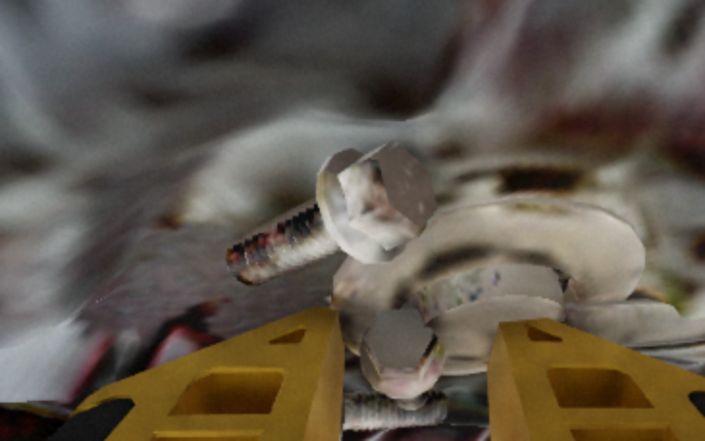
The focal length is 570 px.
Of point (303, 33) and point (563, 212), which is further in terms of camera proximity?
point (563, 212)

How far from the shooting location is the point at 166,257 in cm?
8.6

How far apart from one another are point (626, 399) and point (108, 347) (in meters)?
0.078

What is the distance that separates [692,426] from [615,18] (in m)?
0.046

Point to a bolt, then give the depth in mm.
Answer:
(393, 372), 83 mm

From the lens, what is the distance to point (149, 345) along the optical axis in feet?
0.324

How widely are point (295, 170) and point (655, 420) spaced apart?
4.9 cm

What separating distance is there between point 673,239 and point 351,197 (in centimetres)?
5.3

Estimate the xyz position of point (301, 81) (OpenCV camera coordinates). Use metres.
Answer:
(-0.004, -0.012, 0.051)

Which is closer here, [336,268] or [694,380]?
[694,380]

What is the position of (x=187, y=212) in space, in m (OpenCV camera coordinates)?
(-0.021, -0.001, 0.078)

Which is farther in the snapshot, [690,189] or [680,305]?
[680,305]

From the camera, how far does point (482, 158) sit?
0.067 meters

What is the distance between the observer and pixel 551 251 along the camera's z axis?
7.8 cm

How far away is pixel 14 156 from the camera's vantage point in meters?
0.056

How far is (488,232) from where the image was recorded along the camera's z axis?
0.075 meters

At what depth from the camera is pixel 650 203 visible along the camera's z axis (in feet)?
0.244

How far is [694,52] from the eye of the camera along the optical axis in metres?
0.061
